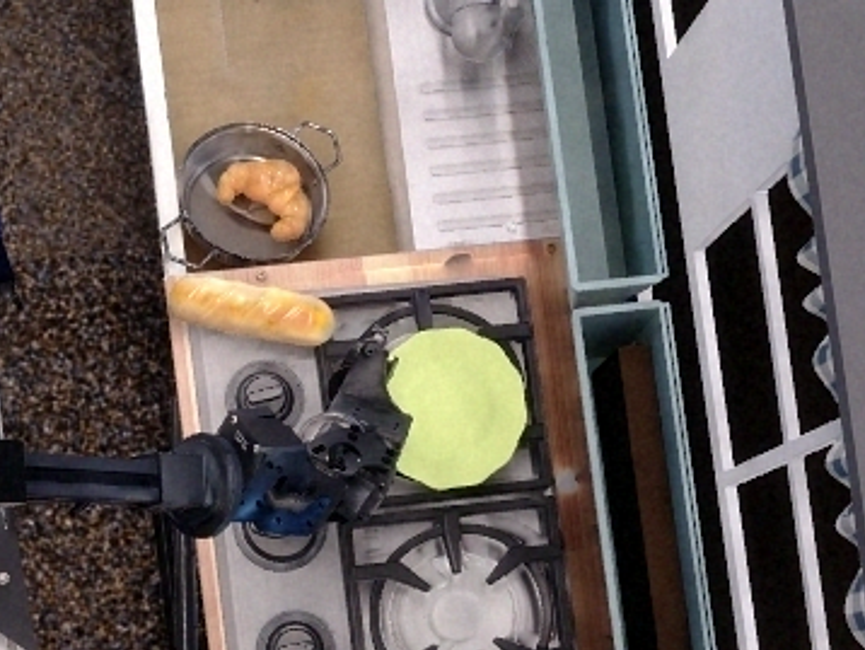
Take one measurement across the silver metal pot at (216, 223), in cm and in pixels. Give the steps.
True span ≈ 9.8 cm
Edge pixels: (178, 197), (328, 193)
Span in pixels = √((328 - 178)² + (197 - 193)²) = 150 px
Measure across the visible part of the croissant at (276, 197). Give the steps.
True span ≈ 6.1 cm
Edge pixels: (231, 166), (309, 219)
Span in pixels = √((309 - 231)² + (219 - 166)²) = 94 px
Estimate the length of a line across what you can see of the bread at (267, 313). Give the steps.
True span ≈ 10.5 cm
Edge pixels: (169, 295), (335, 326)
Span in pixels = √((335 - 169)² + (326 - 295)²) = 169 px
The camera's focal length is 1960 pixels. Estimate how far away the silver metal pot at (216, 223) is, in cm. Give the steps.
Distance from the camera = focal length · true span / span in pixels = 1960 · 9.8 / 150 = 128.1 cm
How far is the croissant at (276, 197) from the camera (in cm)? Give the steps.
Distance from the camera = focal length · true span / span in pixels = 1960 · 6.1 / 94 = 127.2 cm
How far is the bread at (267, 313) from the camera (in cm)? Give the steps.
Distance from the camera = focal length · true span / span in pixels = 1960 · 10.5 / 169 = 121.8 cm
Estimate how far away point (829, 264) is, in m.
0.74
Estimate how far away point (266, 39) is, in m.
1.35
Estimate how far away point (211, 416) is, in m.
1.22
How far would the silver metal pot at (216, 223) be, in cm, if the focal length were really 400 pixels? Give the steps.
Distance from the camera = focal length · true span / span in pixels = 400 · 9.8 / 150 = 26.1 cm
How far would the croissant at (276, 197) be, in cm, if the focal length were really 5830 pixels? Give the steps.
Distance from the camera = focal length · true span / span in pixels = 5830 · 6.1 / 94 = 378.3 cm
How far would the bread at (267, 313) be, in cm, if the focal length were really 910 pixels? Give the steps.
Distance from the camera = focal length · true span / span in pixels = 910 · 10.5 / 169 = 56.5 cm
